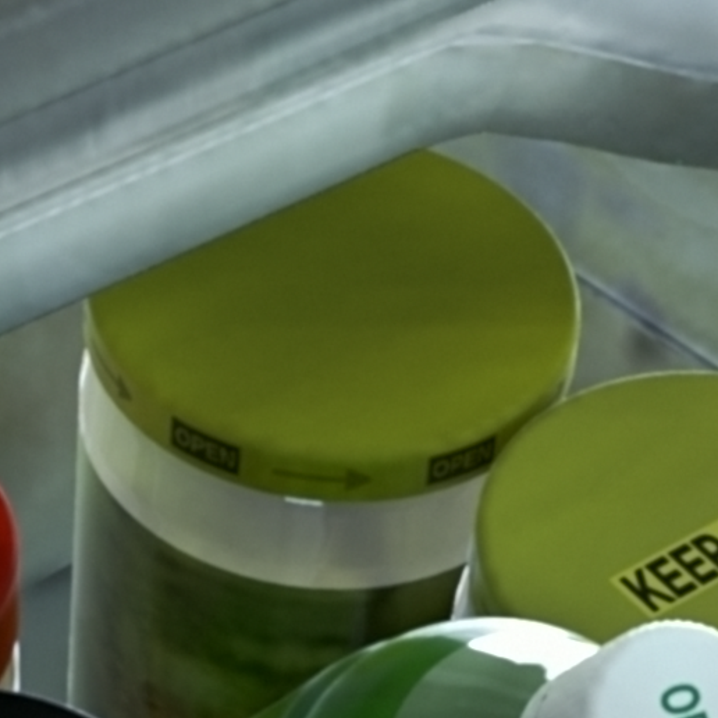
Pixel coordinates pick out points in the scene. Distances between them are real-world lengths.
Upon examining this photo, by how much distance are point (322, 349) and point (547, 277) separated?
0.044m

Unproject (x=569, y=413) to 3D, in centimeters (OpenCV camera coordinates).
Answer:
(3.4, 0.9, 55.8)

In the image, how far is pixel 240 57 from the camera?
50.5 cm

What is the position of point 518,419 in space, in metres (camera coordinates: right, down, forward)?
(0.026, 0.010, 0.558)

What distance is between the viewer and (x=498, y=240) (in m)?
0.587

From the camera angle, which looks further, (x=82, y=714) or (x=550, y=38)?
(x=550, y=38)

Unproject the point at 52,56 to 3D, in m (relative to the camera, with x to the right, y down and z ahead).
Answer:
(-0.043, -0.042, 0.479)

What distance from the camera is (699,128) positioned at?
0.542 metres

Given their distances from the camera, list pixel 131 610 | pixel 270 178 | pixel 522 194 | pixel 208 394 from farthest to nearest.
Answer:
pixel 522 194, pixel 131 610, pixel 208 394, pixel 270 178

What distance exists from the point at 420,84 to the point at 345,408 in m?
0.058

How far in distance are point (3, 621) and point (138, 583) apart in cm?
6.9

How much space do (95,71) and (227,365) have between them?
0.279ft

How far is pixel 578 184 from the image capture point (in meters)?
0.624

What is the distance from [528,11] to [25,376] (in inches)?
6.40

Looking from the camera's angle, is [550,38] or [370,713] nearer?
[370,713]

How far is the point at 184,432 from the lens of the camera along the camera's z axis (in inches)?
21.74

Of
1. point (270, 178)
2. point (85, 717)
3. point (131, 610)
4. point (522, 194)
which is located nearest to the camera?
point (85, 717)

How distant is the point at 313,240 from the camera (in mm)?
583

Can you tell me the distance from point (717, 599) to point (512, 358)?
0.060 metres

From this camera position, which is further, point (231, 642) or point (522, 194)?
point (522, 194)

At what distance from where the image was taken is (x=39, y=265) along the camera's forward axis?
0.492 metres

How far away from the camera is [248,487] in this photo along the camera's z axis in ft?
1.814

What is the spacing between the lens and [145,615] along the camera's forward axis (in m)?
0.586
